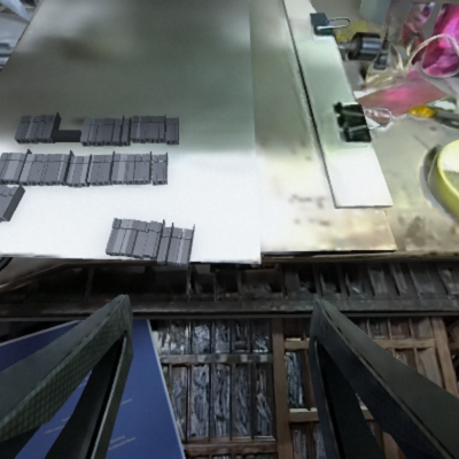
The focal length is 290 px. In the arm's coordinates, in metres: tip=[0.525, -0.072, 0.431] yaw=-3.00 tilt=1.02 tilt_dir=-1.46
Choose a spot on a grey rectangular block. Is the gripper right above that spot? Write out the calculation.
Grey rectangular block: at (7, 216)
Going straight down, the gripper lands at: (204, 365)
Error right in the image ≈ -0.126 m
Error up in the image ≈ 0.062 m
Image right, in the arm's axes = (cos(yaw), sin(yaw)) = (cos(-3.00), sin(-3.00)) = (-0.990, -0.141)
Image up, in the arm's axes = (-sin(yaw), cos(yaw)) = (0.141, -0.990)
Move = error right × image right + error up × image up = -0.126 × (-0.990, -0.141) + 0.062 × (0.141, -0.990) = (0.133, -0.044) m
New position = tip + move = (0.525, -0.072) + (0.133, -0.044) = (0.658, -0.116) m
Length of the move = √(0.133² + (-0.044)²) = 0.140 m
Lined up (within 0.02 m)? 0.140 ≥ 0.02, so no
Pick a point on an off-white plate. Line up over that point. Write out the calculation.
Off-white plate: at (280, 183)
Going straight down, the gripper lands at: (204, 365)
Error right in the image ≈ 0.045 m
Error up in the image ≈ 0.107 m
Image right, in the arm's axes = (cos(yaw), sin(yaw)) = (cos(-3.00), sin(-3.00)) = (-0.990, -0.141)
Image up, in the arm's axes = (-sin(yaw), cos(yaw)) = (0.141, -0.990)
Move = error right × image right + error up × image up = 0.045 × (-0.990, -0.141) + 0.107 × (0.141, -0.990) = (-0.029, -0.112) m
New position = tip + move = (0.525, -0.072) + (-0.029, -0.112) = (0.496, -0.184) m
Length of the move = √((-0.029)² + (-0.112)²) = 0.116 m
Lined up already (within 0.02 m)? 0.116 ≥ 0.02, so no
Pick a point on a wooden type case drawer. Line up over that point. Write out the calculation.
Wooden type case drawer: at (234, 445)
Going straight down, the gripper lands at: (204, 365)
Error right in the image ≈ 0.048 m
Error up in the image ≈ -0.100 m
Image right, in the arm's axes = (cos(yaw), sin(yaw)) = (cos(-3.00), sin(-3.00)) = (-0.990, -0.141)
Image up, in the arm's axes = (-sin(yaw), cos(yaw)) = (0.141, -0.990)
Move = error right × image right + error up × image up = 0.048 × (-0.990, -0.141) + (-0.100) × (0.141, -0.990) = (-0.062, 0.092) m
New position = tip + move = (0.525, -0.072) + (-0.062, 0.092) = (0.463, 0.020) m
Length of the move = √((-0.062)² + 0.092²) = 0.111 m
Lined up already (within 0.02 m)? 0.111 ≥ 0.02, so no
